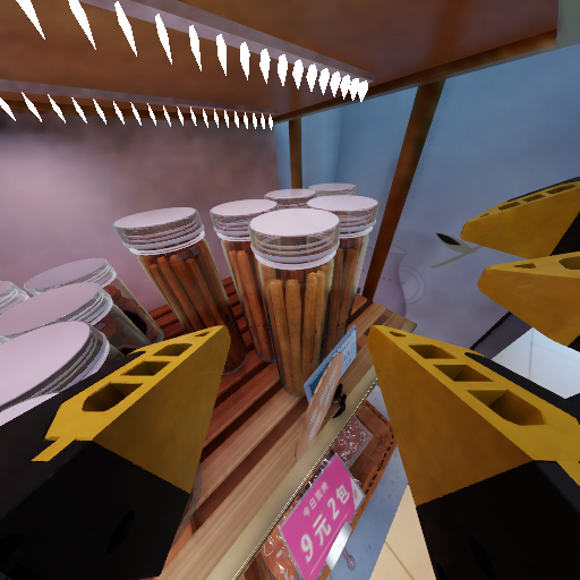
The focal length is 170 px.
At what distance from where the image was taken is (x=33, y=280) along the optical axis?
179mm

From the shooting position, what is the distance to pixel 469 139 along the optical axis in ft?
1.116

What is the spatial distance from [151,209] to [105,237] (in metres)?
0.083

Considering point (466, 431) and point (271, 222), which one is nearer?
point (466, 431)

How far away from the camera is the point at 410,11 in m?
0.096

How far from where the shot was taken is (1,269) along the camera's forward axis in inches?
9.01

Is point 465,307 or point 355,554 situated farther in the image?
point 465,307

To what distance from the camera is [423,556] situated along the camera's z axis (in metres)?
0.683

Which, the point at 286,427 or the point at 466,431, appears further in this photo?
the point at 286,427

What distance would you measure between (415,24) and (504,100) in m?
0.386

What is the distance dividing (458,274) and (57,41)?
0.689 metres

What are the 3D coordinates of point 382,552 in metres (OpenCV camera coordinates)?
(0.379, 1.076, 0.695)

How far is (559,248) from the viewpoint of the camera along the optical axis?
0.131 m

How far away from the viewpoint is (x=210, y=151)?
1.044 ft

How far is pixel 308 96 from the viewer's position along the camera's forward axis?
0.224 m

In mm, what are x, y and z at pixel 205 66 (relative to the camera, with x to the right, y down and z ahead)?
(-68, -181, 137)

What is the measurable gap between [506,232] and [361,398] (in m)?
0.221
